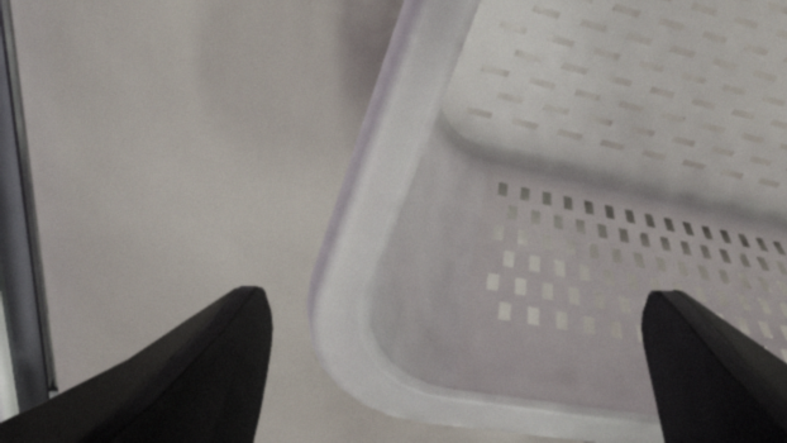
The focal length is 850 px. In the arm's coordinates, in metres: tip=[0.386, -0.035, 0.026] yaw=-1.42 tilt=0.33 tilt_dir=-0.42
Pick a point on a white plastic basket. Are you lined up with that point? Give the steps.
White plastic basket: pixel (399, 305)
Spot straight below the gripper: (419, 101)
Error right in the image ~ -0.006 m
Error up in the image ~ -0.078 m
Image right, in the arm's axes = (cos(yaw), sin(yaw)) = (cos(-1.42), sin(-1.42)) = (0.150, -0.989)
Image up, in the arm's axes = (-sin(yaw), cos(yaw)) = (0.989, 0.150)
Move = error right * image right + error up * image up = -0.006 * (0.150, -0.989) + (-0.078) * (0.989, 0.150) = (-0.078, -0.006) m
New position = tip + move = (0.386, -0.035) + (-0.078, -0.006) = (0.308, -0.041) m
Length of the move = sqrt((-0.078)**2 + (-0.006)**2) = 0.078 m
Lined up (within 0.02 m)? 0.078 >= 0.02, so no
